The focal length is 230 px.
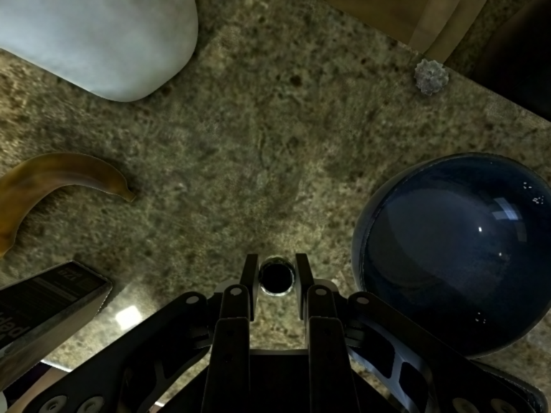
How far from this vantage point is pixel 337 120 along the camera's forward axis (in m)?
0.242

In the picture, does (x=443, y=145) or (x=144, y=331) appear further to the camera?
(x=443, y=145)

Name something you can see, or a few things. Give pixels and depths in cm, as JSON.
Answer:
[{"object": "pepper jar", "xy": [26, 331], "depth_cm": 16.5}, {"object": "small round container", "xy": [283, 277], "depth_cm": 15.1}, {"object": "ripe banana", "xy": [24, 188], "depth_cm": 21.2}]

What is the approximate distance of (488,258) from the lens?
241 mm

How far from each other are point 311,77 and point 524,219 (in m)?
0.245

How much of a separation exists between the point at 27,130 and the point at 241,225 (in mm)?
238

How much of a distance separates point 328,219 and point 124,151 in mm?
229

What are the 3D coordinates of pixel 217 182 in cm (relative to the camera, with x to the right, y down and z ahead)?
(-6.3, -2.6, 24.5)

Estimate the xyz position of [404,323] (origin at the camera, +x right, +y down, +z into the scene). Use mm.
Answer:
(49, 44, 87)

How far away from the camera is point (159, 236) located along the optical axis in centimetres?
25.0

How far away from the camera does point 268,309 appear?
0.263m

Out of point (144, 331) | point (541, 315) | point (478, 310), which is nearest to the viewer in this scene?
point (144, 331)

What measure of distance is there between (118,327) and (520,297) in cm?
41.4

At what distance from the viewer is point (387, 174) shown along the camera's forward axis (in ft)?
0.820

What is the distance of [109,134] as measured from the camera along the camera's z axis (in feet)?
0.777

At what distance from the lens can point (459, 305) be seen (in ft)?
0.787

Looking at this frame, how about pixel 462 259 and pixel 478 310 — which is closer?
pixel 478 310

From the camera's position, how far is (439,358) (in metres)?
0.073
